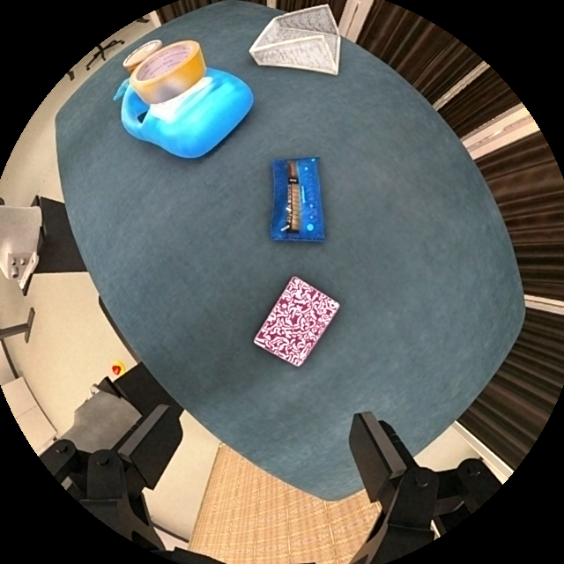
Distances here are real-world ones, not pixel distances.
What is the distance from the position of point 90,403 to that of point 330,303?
42.8 cm

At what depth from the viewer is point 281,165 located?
0.227m

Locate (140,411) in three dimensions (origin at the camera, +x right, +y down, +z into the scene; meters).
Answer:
(-0.252, 0.232, 0.256)

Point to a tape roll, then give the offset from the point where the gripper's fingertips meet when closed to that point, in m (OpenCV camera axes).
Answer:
(188, 76), offset (-0.101, -0.305, 0.058)

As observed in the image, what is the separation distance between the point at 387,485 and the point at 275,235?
0.233 m

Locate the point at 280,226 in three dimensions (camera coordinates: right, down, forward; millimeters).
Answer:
(-1, -63, 228)

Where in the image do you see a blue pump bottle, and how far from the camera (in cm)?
(216, 91), 15.9 cm

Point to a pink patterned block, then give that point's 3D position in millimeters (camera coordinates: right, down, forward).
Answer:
[311,318], at (34, 42, 232)

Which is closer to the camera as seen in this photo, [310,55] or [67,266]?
[310,55]

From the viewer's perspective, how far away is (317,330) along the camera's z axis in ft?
0.766

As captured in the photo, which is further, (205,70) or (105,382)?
(105,382)

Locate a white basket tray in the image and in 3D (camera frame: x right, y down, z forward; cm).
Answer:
[295, 51], at (2.3, -38.3, 18.8)

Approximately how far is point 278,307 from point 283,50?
0.418 metres

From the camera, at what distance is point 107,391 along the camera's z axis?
0.793ft

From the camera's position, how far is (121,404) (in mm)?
236

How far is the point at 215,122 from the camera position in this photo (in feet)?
0.602

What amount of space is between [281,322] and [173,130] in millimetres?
256

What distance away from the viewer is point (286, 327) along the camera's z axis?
23.2 centimetres

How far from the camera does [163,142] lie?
0.595ft

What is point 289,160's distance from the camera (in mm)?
228

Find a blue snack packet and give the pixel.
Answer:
[298,197]

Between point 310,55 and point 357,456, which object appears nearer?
point 357,456
